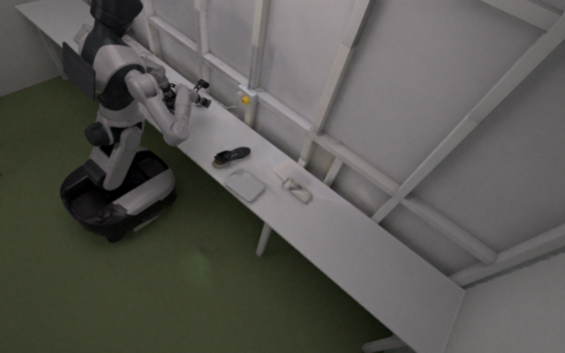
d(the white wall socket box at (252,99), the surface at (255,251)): 1.23 meters
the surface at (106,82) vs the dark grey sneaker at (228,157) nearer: the surface at (106,82)
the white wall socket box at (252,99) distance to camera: 1.89 meters
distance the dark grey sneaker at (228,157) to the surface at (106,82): 0.77 meters
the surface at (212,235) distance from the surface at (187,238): 0.20 meters
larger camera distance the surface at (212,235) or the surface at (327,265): the surface at (212,235)
